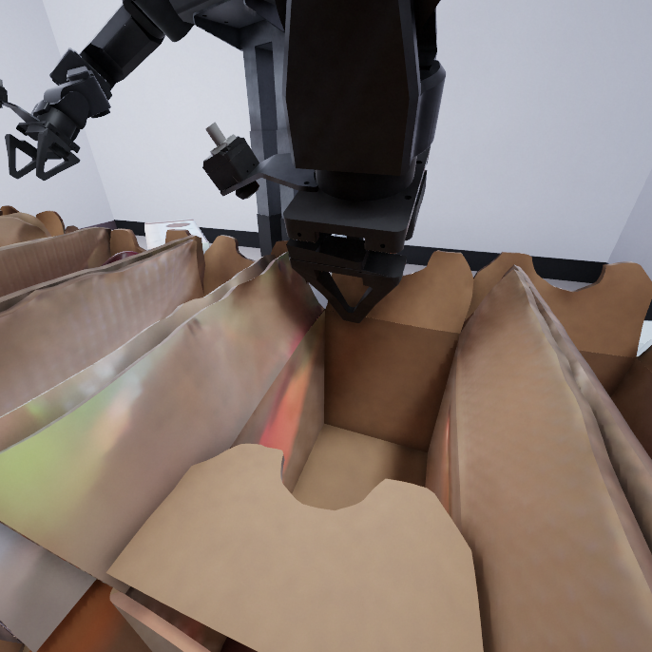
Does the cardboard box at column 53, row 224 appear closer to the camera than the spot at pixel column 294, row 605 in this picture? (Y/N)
N
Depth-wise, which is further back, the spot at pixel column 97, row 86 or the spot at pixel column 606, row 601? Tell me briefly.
The spot at pixel column 97, row 86, by depth.
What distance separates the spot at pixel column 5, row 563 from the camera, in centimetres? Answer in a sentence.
It's 8.9 cm away.
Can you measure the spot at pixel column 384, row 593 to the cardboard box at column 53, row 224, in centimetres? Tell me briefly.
About 50.6 cm, straight-line.
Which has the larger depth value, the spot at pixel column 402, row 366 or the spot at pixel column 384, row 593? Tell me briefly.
Looks like the spot at pixel column 402, row 366.
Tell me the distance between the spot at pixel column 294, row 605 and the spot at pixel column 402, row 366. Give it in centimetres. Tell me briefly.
Approximately 19.4 cm.
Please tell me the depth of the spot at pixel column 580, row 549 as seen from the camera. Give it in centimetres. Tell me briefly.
7.5 cm from the camera.
